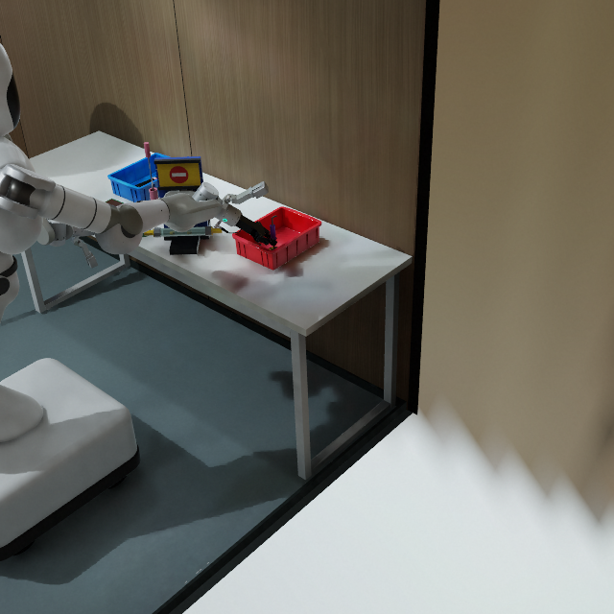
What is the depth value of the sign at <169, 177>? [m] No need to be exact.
2.8
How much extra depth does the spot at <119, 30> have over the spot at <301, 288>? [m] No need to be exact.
0.6
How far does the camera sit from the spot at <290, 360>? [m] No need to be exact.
3.4
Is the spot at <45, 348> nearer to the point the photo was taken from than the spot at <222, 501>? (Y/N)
N.
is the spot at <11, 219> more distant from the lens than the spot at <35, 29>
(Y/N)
N.
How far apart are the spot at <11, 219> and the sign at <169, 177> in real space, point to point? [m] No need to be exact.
0.7
